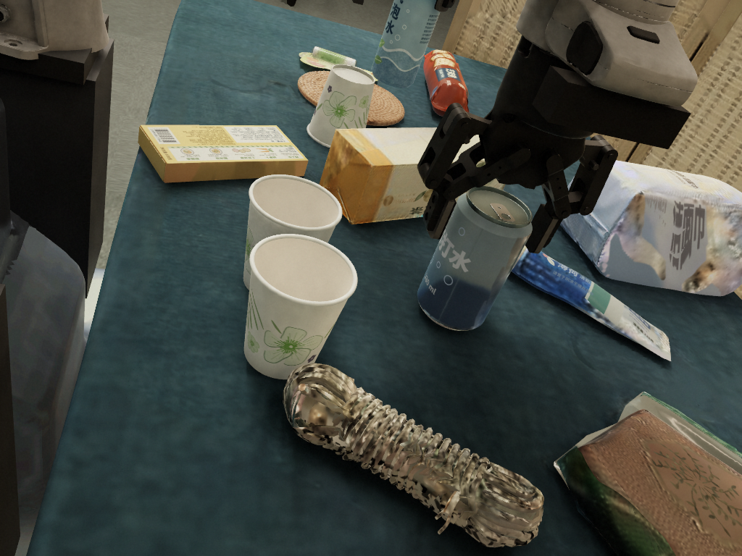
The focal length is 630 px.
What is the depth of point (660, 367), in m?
0.595
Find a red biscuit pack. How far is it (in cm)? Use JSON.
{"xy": [438, 66], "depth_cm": 97.7}
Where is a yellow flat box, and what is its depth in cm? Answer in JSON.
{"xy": [264, 156], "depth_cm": 64.1}
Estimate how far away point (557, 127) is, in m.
0.419
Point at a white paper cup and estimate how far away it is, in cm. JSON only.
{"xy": [299, 284], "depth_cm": 46.1}
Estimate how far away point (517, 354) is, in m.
0.545
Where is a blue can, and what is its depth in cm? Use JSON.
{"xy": [461, 302], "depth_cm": 51.7}
